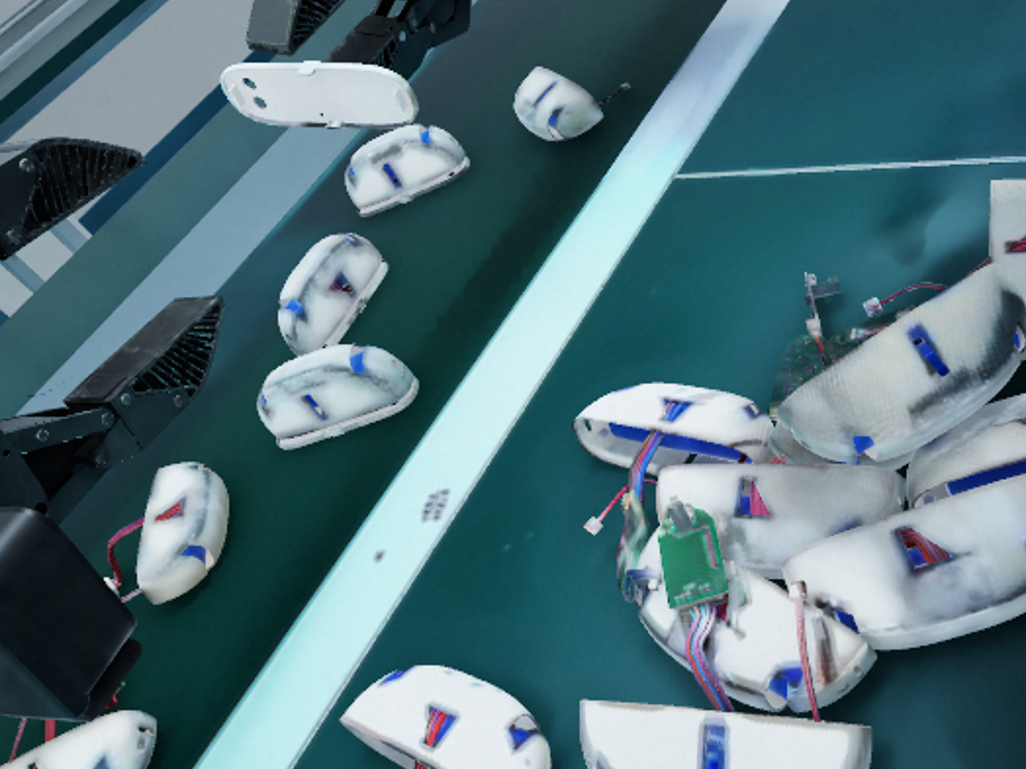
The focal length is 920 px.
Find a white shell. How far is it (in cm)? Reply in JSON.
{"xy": [373, 368], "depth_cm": 50.5}
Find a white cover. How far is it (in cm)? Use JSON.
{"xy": [327, 96], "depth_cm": 40.9}
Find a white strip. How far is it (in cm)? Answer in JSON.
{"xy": [406, 529], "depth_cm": 45.8}
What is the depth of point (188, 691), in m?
0.45
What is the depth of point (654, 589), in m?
0.34
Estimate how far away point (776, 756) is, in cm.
27.3
